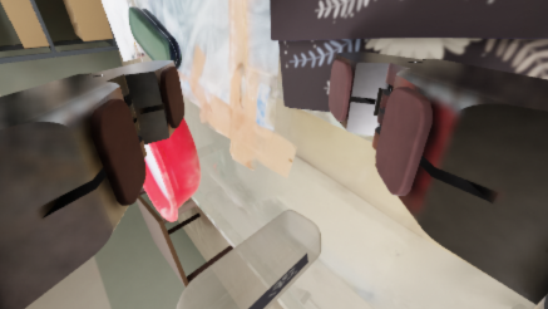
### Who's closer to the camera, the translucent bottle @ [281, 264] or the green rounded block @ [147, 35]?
Should be the translucent bottle.

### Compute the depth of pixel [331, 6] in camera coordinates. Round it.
Estimated at 15 centimeters.

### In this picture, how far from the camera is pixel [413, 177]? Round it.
About 7 centimeters from the camera.

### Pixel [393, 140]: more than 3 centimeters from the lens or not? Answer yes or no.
yes

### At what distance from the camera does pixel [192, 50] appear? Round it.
41 centimeters from the camera.

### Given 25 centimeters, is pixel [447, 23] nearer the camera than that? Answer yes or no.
yes

